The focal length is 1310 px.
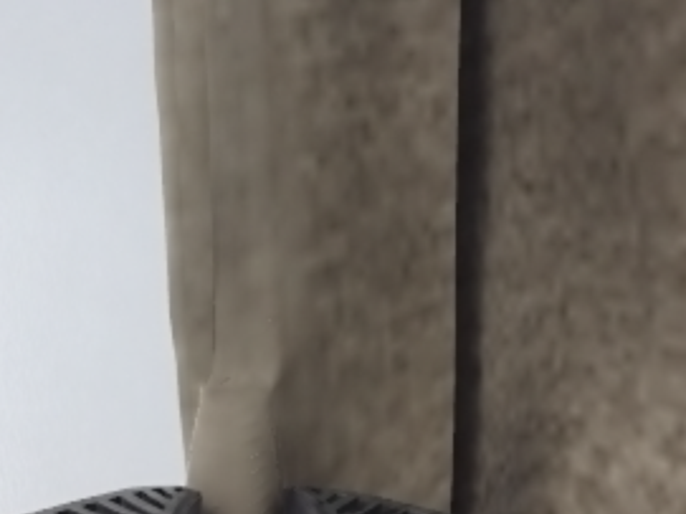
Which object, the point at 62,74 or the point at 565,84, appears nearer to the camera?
the point at 565,84

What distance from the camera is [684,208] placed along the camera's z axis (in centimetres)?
16.5

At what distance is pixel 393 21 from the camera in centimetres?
16.4

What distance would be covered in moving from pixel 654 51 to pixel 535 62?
0.018 meters

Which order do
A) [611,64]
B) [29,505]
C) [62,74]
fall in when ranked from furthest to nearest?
[29,505], [62,74], [611,64]

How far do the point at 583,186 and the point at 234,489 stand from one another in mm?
69

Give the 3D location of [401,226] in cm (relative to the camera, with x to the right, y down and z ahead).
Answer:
(0.7, -0.4, 16.6)

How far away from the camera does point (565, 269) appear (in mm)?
179

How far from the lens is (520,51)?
0.591 ft

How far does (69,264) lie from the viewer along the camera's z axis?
274mm

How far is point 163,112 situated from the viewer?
0.147 metres

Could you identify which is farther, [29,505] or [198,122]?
[29,505]

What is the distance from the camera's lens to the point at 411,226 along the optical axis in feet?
0.550

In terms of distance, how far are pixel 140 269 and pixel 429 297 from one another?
9.8 centimetres

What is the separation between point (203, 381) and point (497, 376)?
2.35 inches

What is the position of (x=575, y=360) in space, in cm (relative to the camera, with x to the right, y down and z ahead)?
(3.1, 1.4, 17.9)

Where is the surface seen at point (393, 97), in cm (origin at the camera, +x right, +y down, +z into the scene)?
(0.6, -2.0, 16.5)

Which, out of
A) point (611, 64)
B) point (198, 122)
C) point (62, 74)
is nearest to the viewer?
point (198, 122)

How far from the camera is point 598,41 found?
17.1 centimetres

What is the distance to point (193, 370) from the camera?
14.3 cm

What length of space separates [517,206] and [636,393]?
0.030 m
